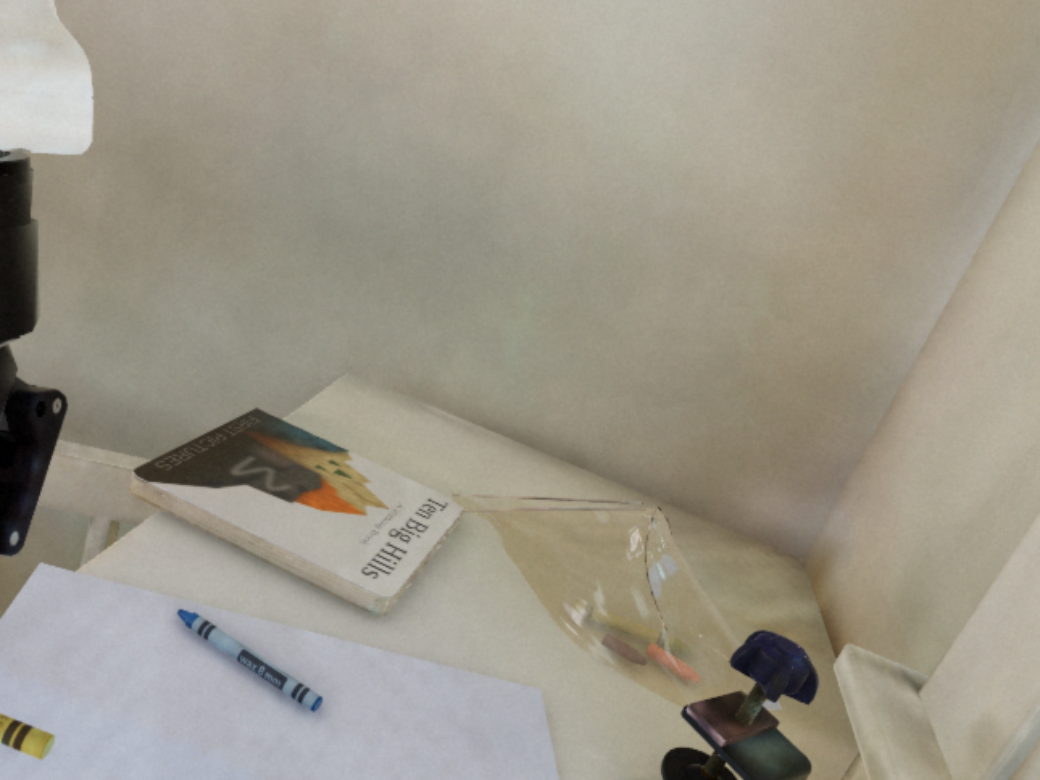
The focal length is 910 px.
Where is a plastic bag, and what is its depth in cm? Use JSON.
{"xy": [647, 595], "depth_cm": 56.8}
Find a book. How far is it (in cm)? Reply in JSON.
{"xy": [341, 493], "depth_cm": 62.2}
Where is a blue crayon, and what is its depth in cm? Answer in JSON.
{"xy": [302, 695], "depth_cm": 43.8}
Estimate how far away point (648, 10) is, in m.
0.74
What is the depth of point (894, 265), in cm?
75.2
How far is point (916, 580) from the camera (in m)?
0.61
